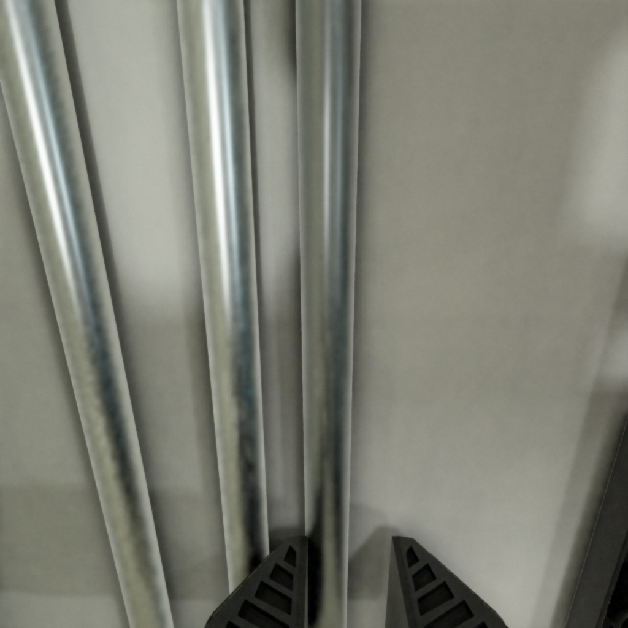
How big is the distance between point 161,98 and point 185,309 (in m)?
0.035

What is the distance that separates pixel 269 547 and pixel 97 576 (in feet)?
0.131

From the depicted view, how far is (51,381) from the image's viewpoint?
0.331 feet

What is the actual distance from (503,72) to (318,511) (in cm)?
8.3

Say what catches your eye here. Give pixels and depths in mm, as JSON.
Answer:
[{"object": "silver metal rod", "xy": [328, 257], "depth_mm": 83}]

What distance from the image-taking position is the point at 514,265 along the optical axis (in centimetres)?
9.4

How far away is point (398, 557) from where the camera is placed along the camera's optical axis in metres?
0.105

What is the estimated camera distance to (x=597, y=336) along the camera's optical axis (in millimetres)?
100

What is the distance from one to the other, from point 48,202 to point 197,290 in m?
0.027

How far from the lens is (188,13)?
70 millimetres

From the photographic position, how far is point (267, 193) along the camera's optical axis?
88 millimetres

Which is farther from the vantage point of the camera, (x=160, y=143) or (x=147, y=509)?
(x=147, y=509)

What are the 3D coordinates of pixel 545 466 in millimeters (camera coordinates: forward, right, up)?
(111, 48, -32)

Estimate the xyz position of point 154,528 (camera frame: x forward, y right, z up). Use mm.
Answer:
(111, -33, -45)

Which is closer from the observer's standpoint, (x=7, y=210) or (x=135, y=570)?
(x=7, y=210)

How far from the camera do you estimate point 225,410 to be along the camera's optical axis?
0.094 m

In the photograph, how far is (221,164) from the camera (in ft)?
0.253
